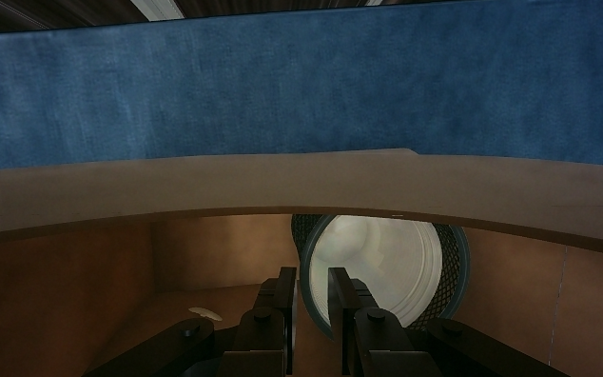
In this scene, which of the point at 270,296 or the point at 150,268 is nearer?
the point at 270,296

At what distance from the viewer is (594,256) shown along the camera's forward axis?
9.7 cm

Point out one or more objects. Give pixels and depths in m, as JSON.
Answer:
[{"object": "black mesh pen cup", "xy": [461, 241], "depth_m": 0.139}]

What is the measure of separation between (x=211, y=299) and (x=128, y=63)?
0.19m

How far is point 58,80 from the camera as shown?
205 mm

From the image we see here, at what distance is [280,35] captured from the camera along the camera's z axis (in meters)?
0.22

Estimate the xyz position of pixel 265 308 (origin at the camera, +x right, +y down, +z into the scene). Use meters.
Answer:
(-0.010, 0.035, 0.081)

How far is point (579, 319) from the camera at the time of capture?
0.333ft

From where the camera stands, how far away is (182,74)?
0.700ft

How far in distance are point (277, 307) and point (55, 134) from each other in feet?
0.75

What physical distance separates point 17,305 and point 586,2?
42.7cm

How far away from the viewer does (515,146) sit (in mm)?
249

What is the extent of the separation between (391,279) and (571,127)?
0.757 feet

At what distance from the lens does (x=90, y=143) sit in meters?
0.21

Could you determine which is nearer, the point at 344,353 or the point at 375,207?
the point at 375,207

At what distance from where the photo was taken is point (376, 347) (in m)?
0.07

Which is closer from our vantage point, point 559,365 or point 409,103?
point 559,365

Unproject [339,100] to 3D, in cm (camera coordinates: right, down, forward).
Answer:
(3.1, -7.2, 22.8)
